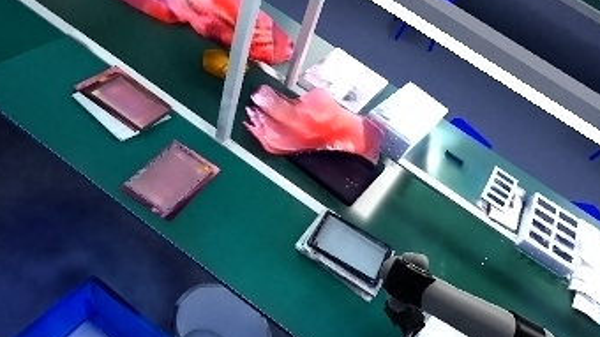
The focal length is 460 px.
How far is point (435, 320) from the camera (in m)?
1.405
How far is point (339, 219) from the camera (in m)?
1.523
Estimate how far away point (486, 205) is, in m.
1.879
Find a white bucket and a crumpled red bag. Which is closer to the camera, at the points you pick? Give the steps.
White bucket: pixel (205, 323), depth: about 195.9 cm
Crumpled red bag: pixel (292, 129), depth: about 170.3 cm
Depths: 170.3 < 195.9
Closer to the camera: crumpled red bag
